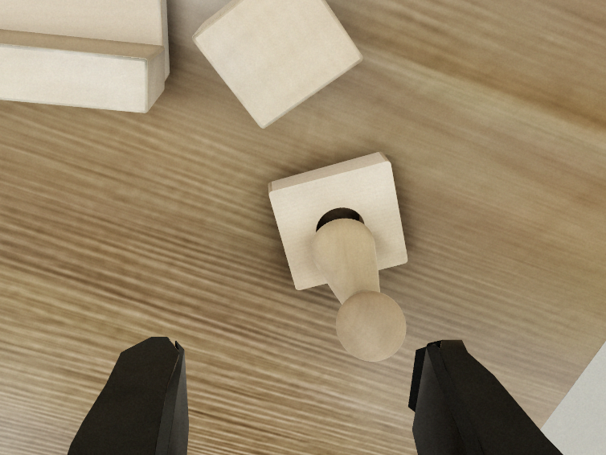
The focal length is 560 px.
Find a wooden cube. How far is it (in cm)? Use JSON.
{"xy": [291, 17], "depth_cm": 13.2}
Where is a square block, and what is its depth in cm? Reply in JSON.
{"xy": [350, 188], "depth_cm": 20.2}
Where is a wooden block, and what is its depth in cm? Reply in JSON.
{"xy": [132, 73], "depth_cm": 15.2}
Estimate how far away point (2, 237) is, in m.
0.217
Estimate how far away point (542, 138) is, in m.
0.208
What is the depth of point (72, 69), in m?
0.151
